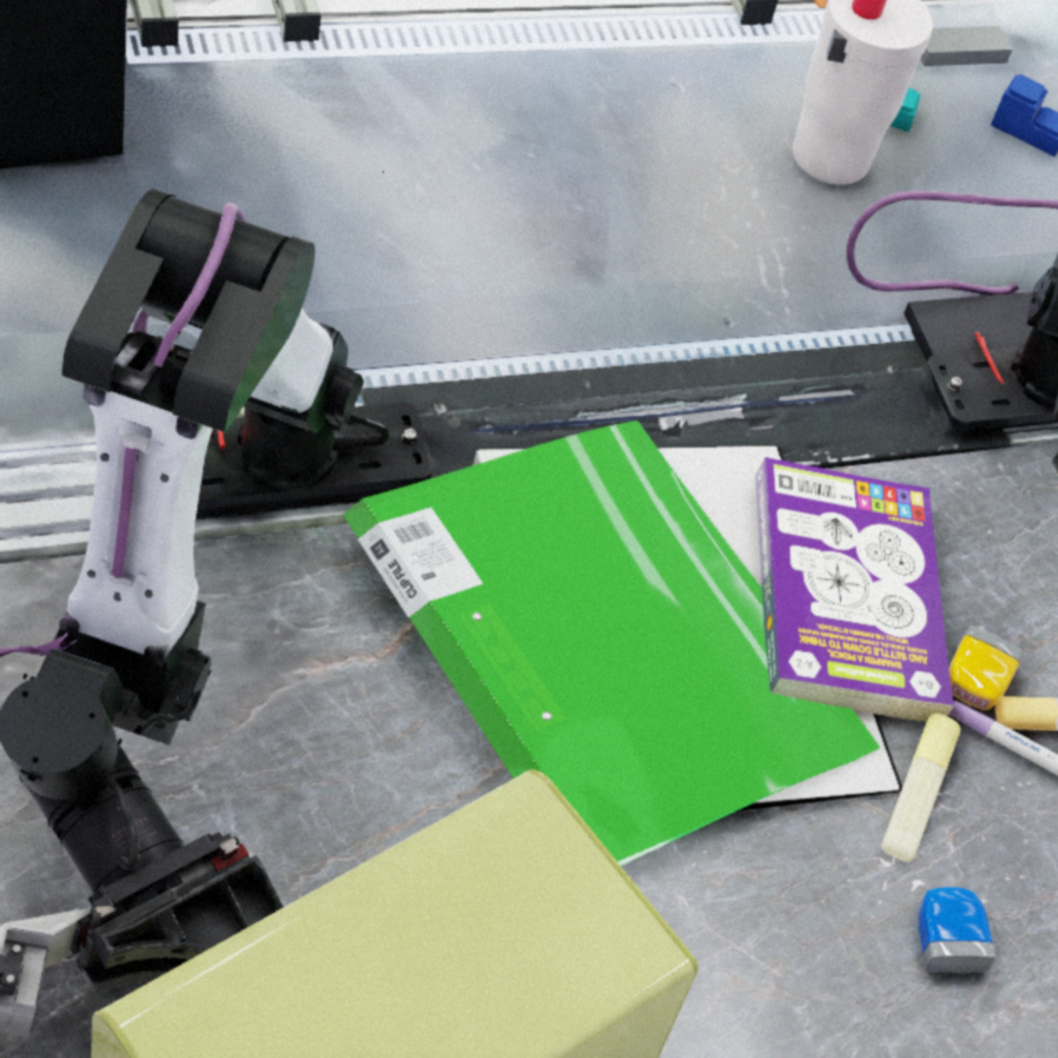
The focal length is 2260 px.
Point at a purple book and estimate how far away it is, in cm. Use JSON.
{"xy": [892, 659], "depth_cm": 157.1}
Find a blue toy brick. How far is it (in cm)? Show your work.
Position in the image: (1033, 123)
Edges: (1023, 140), (1048, 89)
Size in pixels = √((1048 − 1023)² + (140 − 89)²) = 57 px
Physical size ≈ 4.9 cm
Depth = focal length × physical size ÷ size in pixels = 2260 × 4.9 ÷ 57 = 194.3 cm
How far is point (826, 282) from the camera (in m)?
1.827
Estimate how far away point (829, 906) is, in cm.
146.8
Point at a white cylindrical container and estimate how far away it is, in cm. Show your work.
Position in the image: (847, 95)
Edges: (804, 96), (889, 126)
Size in pixels = √((889 − 804)² + (126 − 96)²) = 90 px
Physical size ≈ 7.4 cm
Depth = focal length × physical size ÷ size in pixels = 2260 × 7.4 ÷ 90 = 185.8 cm
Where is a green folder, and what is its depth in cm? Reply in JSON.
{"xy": [600, 631], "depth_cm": 152.9}
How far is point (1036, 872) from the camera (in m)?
1.519
